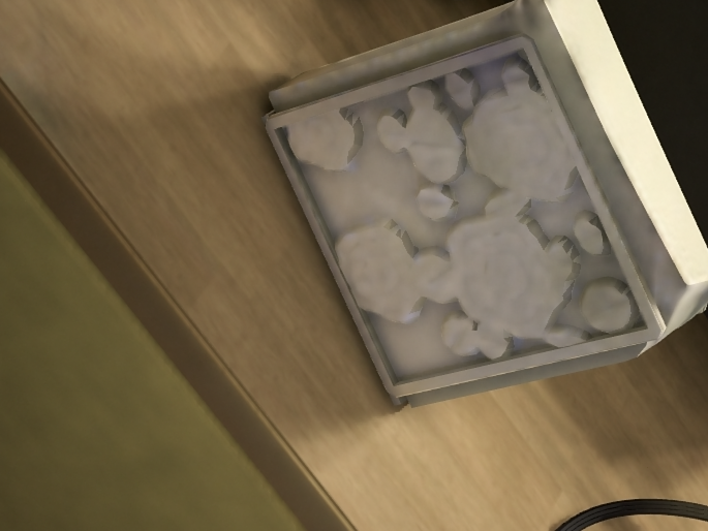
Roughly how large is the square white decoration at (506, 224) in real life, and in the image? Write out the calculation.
True size ≈ 15.9 cm
Opposite edges: (419, 34), (574, 371)
Apparent size = sqrt((574 - 419)^2 + (371 - 34)^2) = 371 px
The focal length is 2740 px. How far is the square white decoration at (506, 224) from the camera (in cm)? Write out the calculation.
Distance = focal length * true size / apparent size = 2740 * 15.9 / 371 = 117.4 cm
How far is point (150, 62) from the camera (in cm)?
116.2
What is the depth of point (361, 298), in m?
1.215
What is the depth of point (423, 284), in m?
1.190
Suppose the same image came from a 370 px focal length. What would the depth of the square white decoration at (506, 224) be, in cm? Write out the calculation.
Distance = focal length * true size / apparent size = 370 * 15.9 / 371 = 15.9 cm
